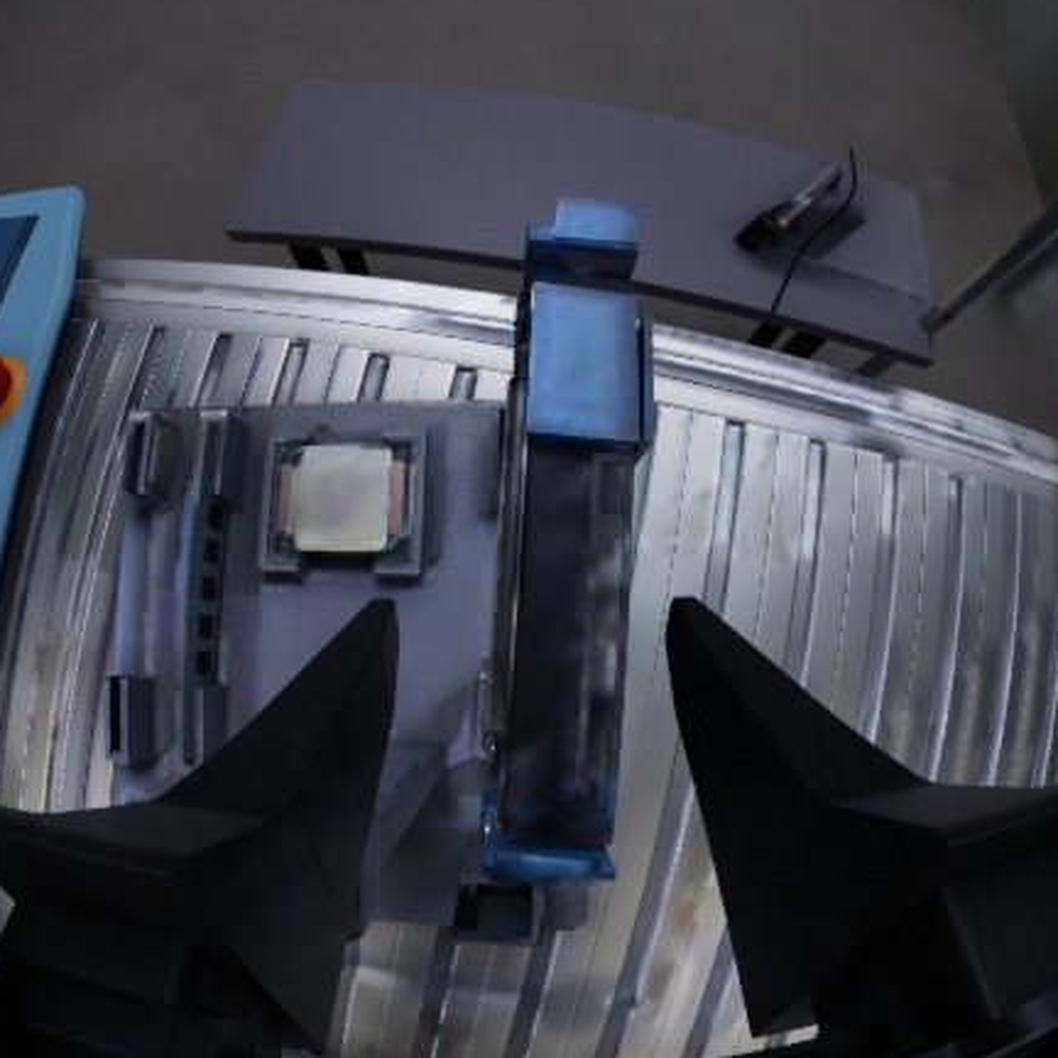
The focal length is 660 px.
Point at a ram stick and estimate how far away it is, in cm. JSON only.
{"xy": [204, 525], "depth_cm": 24.0}
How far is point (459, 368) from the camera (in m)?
0.284
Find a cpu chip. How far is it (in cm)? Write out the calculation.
Position in the image: (309, 495)
Endpoints: (341, 443), (341, 555)
Apparent span = 555 - 443 = 112 px
True span ~ 4.5 cm
Distance = focal length * true span / apparent span = 660 * 4.5 / 112 = 26.5 cm
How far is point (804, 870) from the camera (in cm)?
6.5
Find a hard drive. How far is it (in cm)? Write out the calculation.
Position in the image: (596, 451)
Endpoints: (497, 537), (631, 546)
Apparent span = sqrt((631 - 497)**2 + (546 - 537)**2) = 134 px
True span ~ 2.1 cm
Distance = focal length * true span / apparent span = 660 * 2.1 / 134 = 10.3 cm
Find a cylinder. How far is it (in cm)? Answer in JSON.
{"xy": [797, 199], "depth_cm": 59.9}
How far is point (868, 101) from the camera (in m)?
1.103
